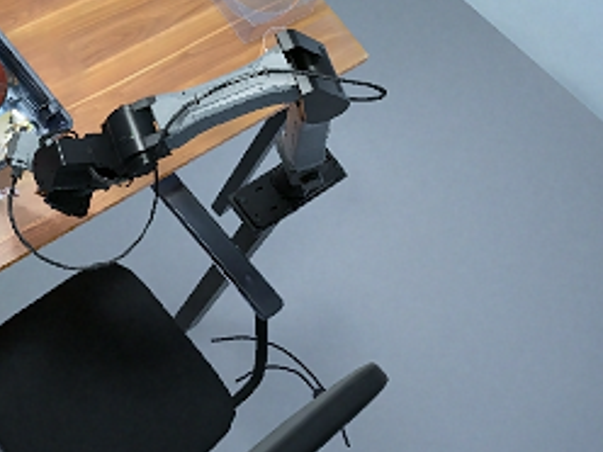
* **greater camera distance (point 81,419, point 331,115):** Point 81,419.
* **direct distance point 292,78–the black chair near 66,421:** 78 centimetres.
* **Euclidean point 81,419–point 10,78:** 58 centimetres.
* **farther from lens, point 40,161 or the black chair near 66,421:** The black chair near 66,421.
